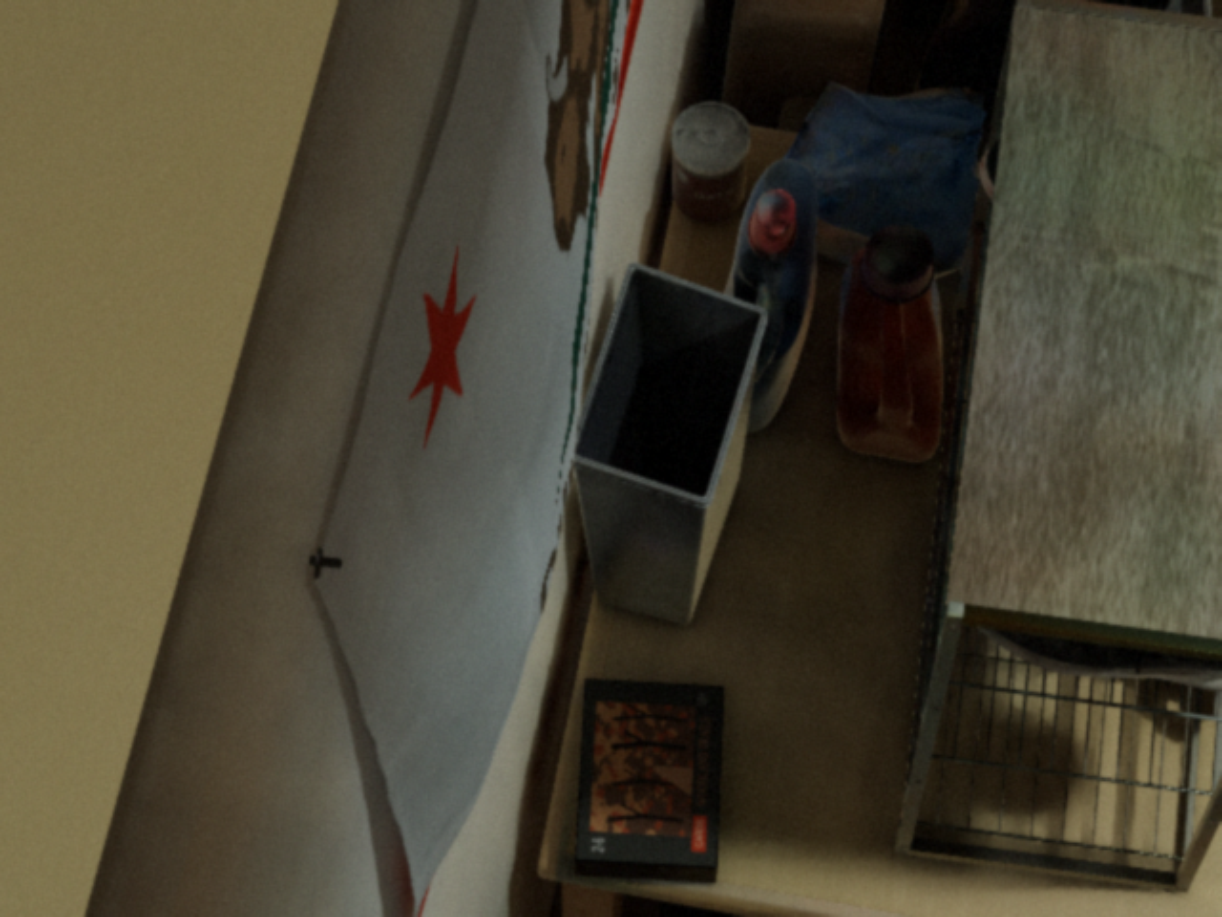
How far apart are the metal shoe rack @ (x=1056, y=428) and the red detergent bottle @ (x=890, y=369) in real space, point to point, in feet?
approximately 1.7 ft
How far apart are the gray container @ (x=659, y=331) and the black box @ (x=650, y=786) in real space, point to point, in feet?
approximately 1.5 ft
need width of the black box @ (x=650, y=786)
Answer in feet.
approximately 0.5 ft
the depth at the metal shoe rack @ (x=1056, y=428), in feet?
approximately 9.9 ft
